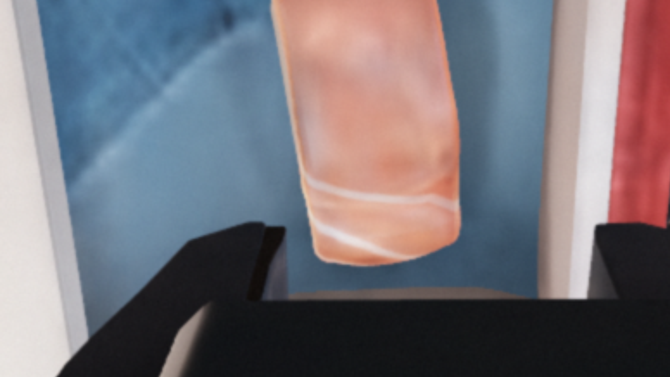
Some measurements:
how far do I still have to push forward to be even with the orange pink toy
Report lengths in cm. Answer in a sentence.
The gripper's remaining advance to be level with the orange pink toy is 5.1 cm.
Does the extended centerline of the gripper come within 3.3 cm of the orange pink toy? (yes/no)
yes
